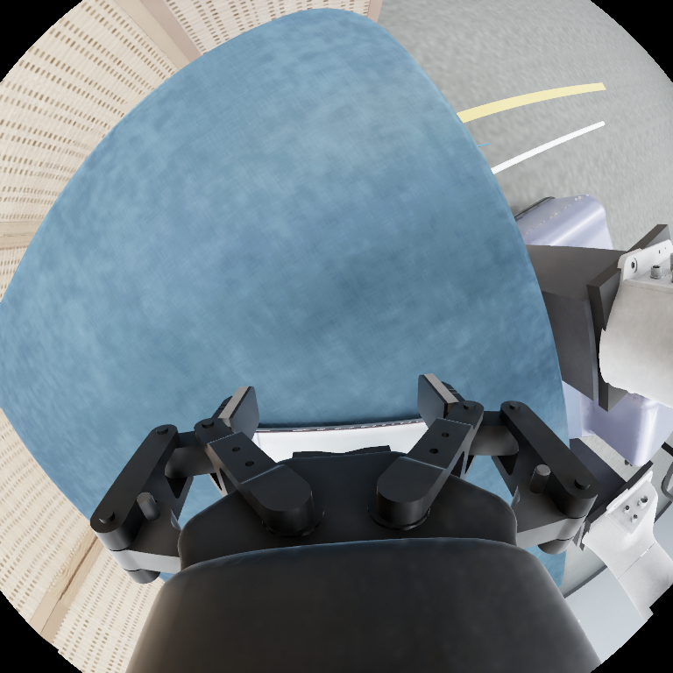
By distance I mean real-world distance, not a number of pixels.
the spot at x=154, y=256 → the spot at x=222, y=275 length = 6.3 cm
the spot at x=384, y=78 depth estimate = 16.2 cm
point-to-point distance the spot at x=206, y=400–the spot at x=309, y=161 = 20.9 cm
greater camera distance (the spot at x=222, y=275, the spot at x=236, y=464) = the spot at x=222, y=275
the spot at x=309, y=161 camera range = 18.2 cm
the spot at x=206, y=400 camera distance = 23.1 cm
the spot at x=236, y=464 to the spot at x=384, y=78 straight line = 26.1 cm
sensor-to-spot at x=45, y=237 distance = 17.9 cm
